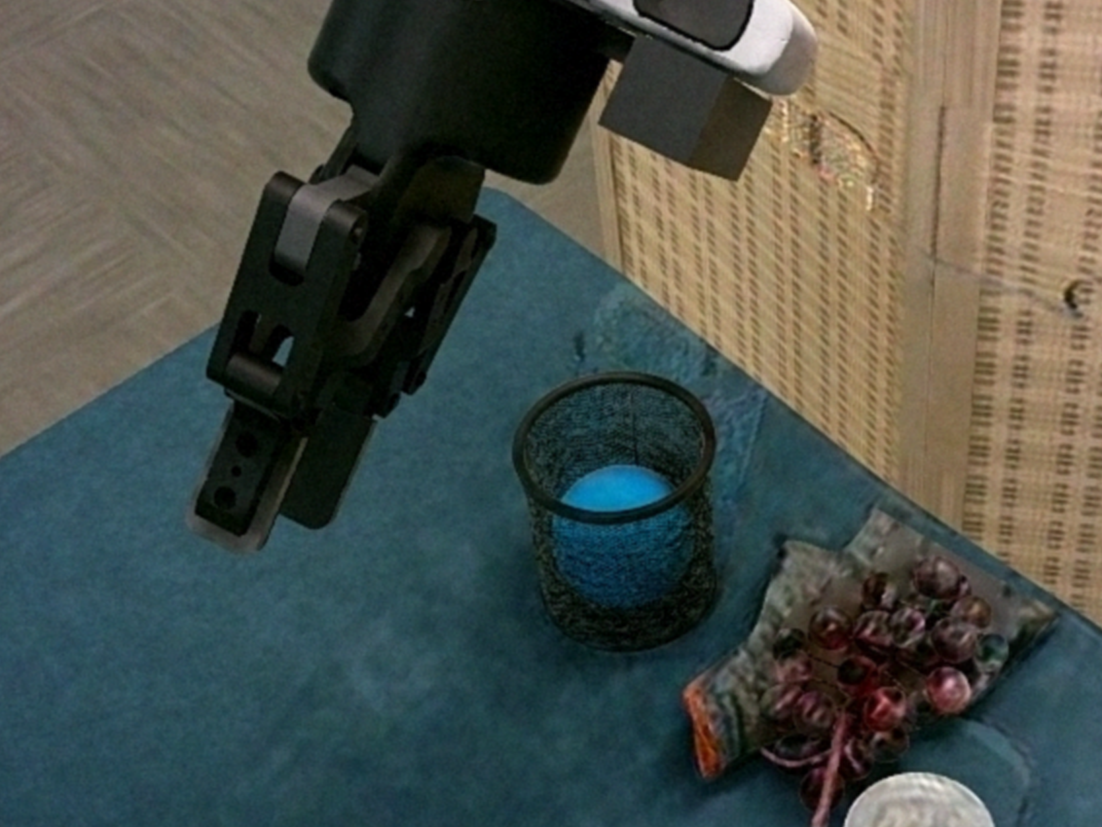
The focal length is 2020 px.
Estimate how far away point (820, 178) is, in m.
1.508
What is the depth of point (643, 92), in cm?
50.6
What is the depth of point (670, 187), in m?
1.755
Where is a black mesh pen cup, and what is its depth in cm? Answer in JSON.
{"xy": [696, 588], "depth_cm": 89.5}
